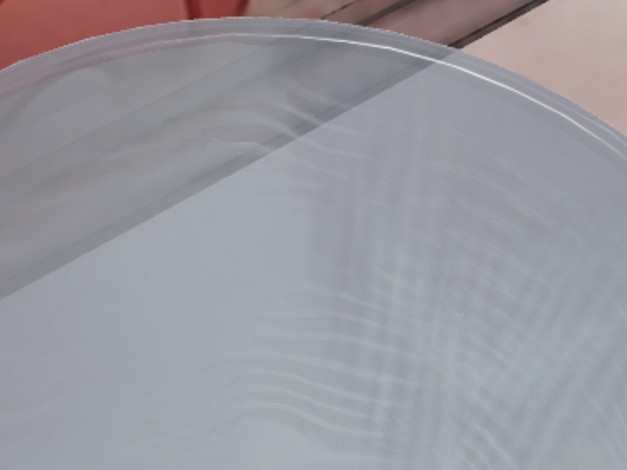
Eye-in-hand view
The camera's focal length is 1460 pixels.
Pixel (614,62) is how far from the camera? 311mm
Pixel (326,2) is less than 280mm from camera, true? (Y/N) N
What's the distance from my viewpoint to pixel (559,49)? 312mm
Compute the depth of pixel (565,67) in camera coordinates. 309mm
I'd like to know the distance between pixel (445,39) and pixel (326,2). 58mm
